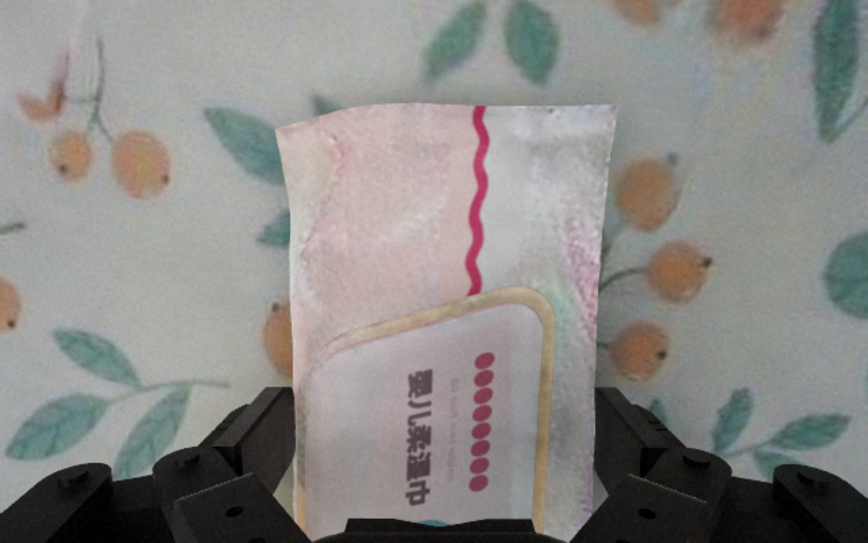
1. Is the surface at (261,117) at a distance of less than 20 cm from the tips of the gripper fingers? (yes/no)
Yes
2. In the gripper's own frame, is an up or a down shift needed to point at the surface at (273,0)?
Up
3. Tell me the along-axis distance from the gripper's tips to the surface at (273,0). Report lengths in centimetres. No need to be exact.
Approx. 2 cm
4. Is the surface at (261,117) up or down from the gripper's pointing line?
Up
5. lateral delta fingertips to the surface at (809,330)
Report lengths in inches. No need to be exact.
Right: 5 in
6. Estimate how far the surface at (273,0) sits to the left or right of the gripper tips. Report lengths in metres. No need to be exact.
Left: 0.05 m
